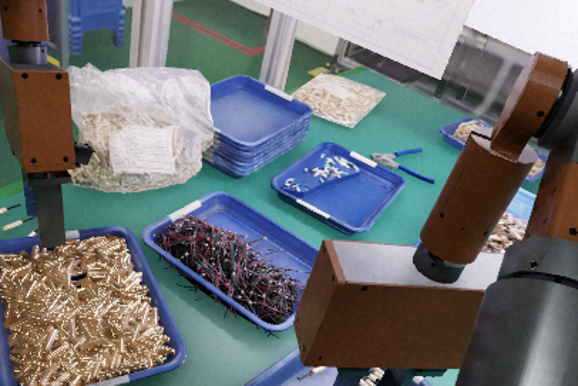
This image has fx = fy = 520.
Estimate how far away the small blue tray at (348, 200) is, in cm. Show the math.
Actual size ≈ 16.5 cm
Edge pixels: (294, 162), (382, 210)
Apparent size = √((382 - 294)² + (210 - 162)²) = 100 px
Depth = focal length · actual size / apparent size = 520 · 16.5 / 100 = 85.8 cm
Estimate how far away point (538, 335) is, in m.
0.21
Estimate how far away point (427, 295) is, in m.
0.35
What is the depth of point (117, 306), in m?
0.54
